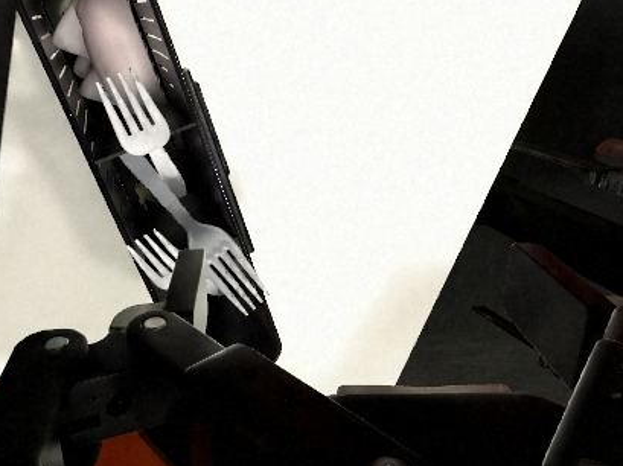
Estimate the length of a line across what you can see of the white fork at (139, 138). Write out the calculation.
Physical span ≈ 2.5 cm
Edges: (123, 147), (167, 125)
Apparent span = √((167 − 123)² + (147 − 125)²) = 49 px
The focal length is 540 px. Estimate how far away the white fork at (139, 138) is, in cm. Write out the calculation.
Distance from the camera = focal length × physical span ÷ apparent span = 540 × 2.5 ÷ 49 = 27.6 cm
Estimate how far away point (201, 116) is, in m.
0.306
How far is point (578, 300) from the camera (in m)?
0.122
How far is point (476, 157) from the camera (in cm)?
48.1
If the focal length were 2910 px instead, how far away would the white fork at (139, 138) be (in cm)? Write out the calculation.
Distance from the camera = focal length × physical span ÷ apparent span = 2910 × 2.5 ÷ 49 = 148.5 cm
